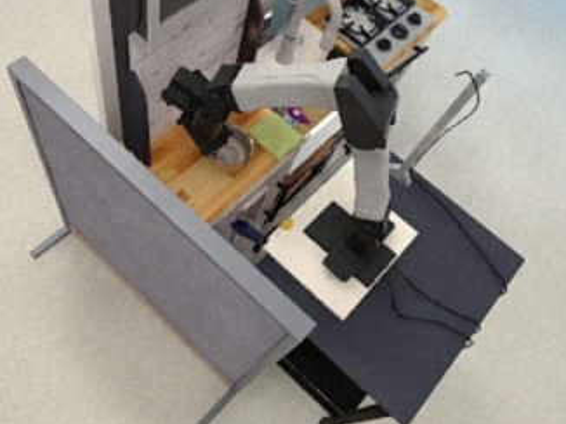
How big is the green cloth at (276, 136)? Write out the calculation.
Actual size ≈ 9.9 cm
Endpoints: (262, 121), (289, 149)
Size in the image = √((289 − 262)² + (149 − 121)²) = 39 px
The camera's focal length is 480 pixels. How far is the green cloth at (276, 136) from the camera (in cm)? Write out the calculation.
Depth = focal length × actual size ÷ size in the image = 480 × 9.9 ÷ 39 = 121.8 cm
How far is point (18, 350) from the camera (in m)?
1.41
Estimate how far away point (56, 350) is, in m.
1.42
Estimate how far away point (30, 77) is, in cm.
92.6
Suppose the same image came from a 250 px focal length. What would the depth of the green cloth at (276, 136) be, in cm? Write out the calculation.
Depth = focal length × actual size ÷ size in the image = 250 × 9.9 ÷ 39 = 63.5 cm
